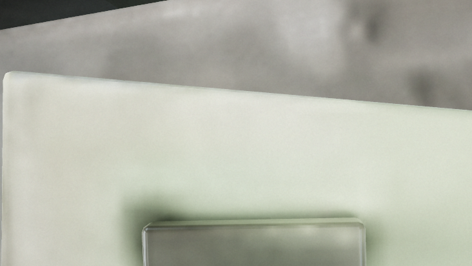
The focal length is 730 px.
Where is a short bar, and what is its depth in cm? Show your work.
Pixel: (284, 254)
Edges: (143, 257), (366, 253)
Span in the image = sqrt((366 - 143)^2 + (257 - 253)^2) = 223 px
True span ≈ 6.1 cm
Depth = focal length * true span / span in the image = 730 * 6.1 / 223 = 20.0 cm
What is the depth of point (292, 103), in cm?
21.0
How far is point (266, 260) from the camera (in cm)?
20.1
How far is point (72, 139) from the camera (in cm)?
21.3
